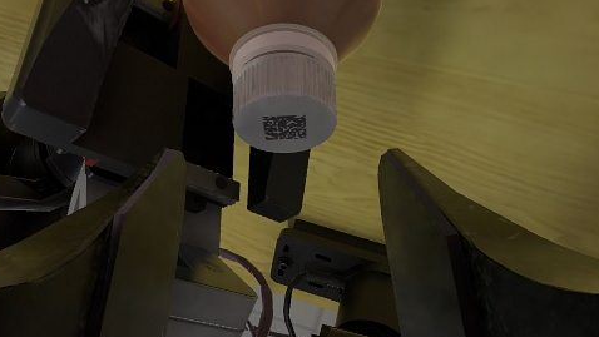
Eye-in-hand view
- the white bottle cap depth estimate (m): 0.132
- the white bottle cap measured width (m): 0.027
